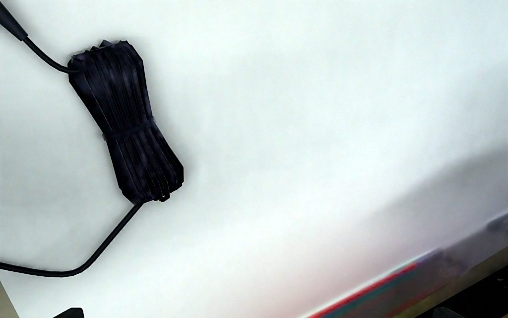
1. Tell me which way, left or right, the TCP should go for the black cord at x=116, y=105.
Easy: left.
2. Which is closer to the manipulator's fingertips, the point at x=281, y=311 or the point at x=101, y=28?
The point at x=101, y=28 is nearer.
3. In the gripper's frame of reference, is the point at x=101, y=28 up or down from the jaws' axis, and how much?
Shift 68 millimeters up.
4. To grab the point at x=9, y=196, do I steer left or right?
Confirmed: left.
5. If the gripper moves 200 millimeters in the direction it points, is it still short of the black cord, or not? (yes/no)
no
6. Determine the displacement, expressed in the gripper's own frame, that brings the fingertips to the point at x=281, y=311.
Shift 16 millimeters right, 112 millimeters down and 138 millimeters forward.
